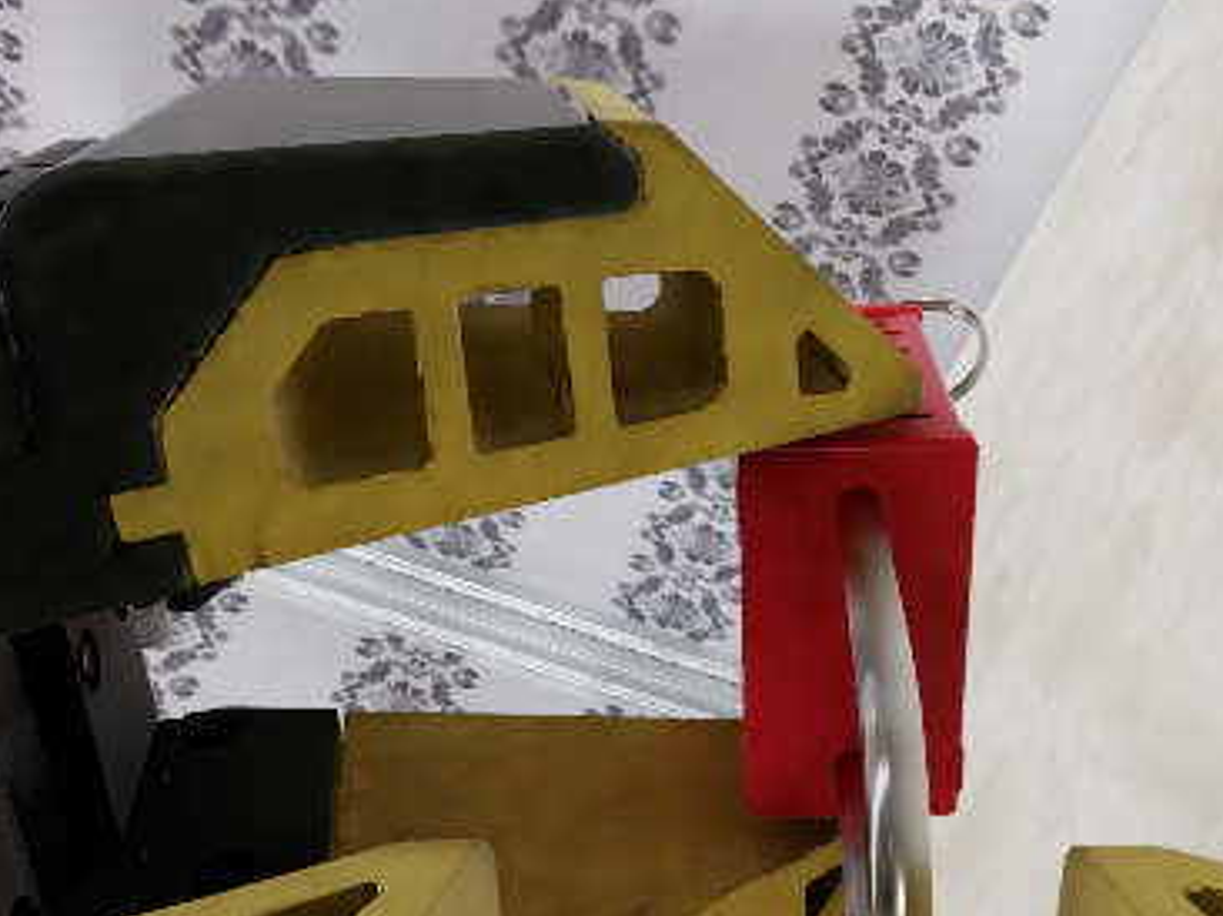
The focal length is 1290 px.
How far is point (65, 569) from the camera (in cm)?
7.4
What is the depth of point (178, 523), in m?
0.077
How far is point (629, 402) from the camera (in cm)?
9.9
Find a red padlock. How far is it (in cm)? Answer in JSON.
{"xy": [837, 663], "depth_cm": 11.6}
